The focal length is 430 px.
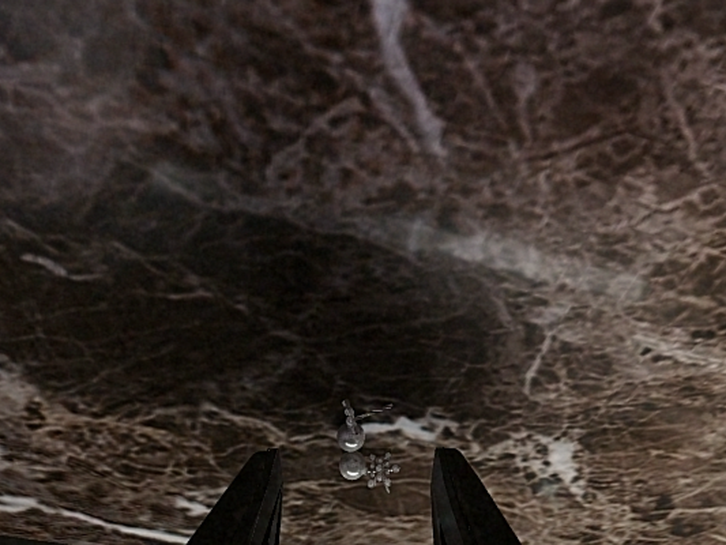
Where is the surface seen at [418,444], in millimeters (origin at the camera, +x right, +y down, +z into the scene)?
(15, 47, 116)

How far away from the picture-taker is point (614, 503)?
0.129m

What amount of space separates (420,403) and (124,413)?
2.99 inches

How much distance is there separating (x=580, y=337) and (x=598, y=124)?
1.85 inches

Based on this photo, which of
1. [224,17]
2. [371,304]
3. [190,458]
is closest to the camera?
[224,17]

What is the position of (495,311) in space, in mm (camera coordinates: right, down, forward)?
(29, 8, 93)

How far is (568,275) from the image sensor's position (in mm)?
88

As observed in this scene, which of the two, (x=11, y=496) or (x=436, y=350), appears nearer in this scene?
(x=436, y=350)

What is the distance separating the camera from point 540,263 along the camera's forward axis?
87mm

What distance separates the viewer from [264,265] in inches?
3.45

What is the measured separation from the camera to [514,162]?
3.00 inches

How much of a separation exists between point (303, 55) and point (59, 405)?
4.12 inches

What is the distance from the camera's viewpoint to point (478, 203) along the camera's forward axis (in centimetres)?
8.0

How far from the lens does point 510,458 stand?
0.388 ft

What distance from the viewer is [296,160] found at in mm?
76

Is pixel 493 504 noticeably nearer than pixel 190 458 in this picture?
Yes

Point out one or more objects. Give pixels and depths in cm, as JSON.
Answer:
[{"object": "pearl earring", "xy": [350, 435], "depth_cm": 10.6}]

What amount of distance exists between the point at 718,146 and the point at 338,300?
7.5 cm
